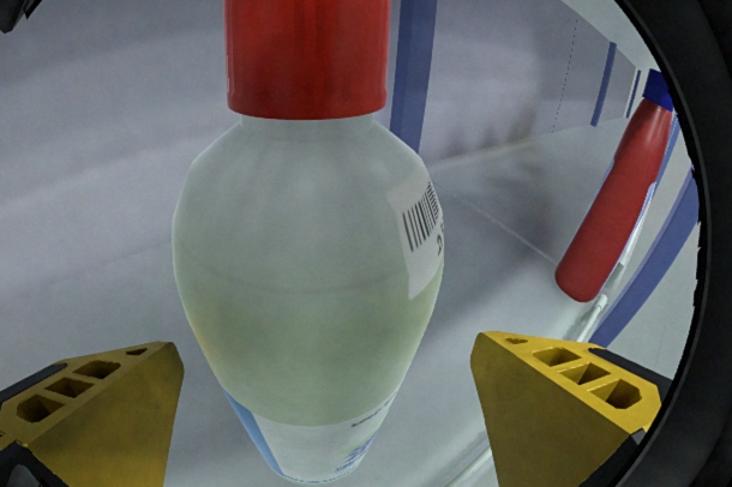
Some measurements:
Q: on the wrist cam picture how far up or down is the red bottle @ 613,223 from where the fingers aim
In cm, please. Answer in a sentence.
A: The up/down move of the end effector in its own frame that lines it up with the red bottle @ 613,223 is 0.3 cm up.
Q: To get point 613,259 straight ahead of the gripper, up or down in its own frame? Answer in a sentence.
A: In the gripper frame, pointing straight at point 613,259 requires the gripper to move down.
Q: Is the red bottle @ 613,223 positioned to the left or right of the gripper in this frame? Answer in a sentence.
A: With respect to the fingers, the red bottle @ 613,223 is located on the right.
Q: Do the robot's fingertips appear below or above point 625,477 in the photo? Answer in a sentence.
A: In the photo, the robot's fingertips are above point 625,477.
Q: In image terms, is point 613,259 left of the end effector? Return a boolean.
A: false
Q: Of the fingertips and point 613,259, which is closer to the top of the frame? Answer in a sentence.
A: Point 613,259 is nearer the top of the frame than the fingertips.
